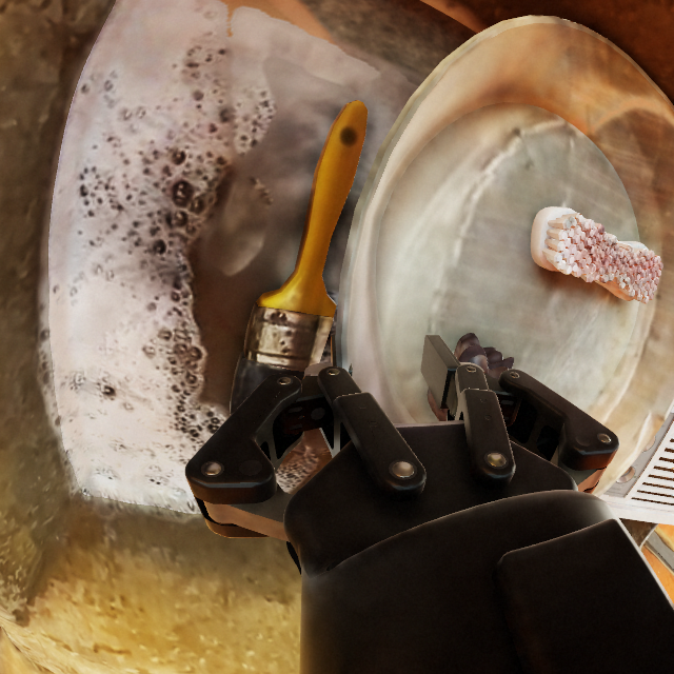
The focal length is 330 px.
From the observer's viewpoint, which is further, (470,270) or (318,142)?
(470,270)

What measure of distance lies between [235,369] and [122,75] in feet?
0.702

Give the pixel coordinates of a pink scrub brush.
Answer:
(635, 271)

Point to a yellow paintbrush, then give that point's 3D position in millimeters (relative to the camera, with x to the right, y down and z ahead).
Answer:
(282, 335), at (-34, -1, 207)

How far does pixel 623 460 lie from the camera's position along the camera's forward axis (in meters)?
0.242

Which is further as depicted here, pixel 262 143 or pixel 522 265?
pixel 522 265

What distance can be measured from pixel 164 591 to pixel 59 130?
1.093ft

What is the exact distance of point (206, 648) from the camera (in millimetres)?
170

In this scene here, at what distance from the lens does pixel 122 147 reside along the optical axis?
15.1cm

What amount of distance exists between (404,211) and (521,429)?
141 millimetres

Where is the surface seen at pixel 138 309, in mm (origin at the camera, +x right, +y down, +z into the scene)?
(-131, -18, 193)

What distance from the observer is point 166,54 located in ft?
0.432

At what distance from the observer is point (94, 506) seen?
0.221 m

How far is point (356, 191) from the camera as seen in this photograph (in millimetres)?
192

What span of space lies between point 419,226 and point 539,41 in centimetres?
14.5

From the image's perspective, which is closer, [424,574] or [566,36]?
[424,574]

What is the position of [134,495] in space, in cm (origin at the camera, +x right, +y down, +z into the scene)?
(-18.7, 14.7, 24.6)

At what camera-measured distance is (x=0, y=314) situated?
11.5cm

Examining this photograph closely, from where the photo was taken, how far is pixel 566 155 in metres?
0.197
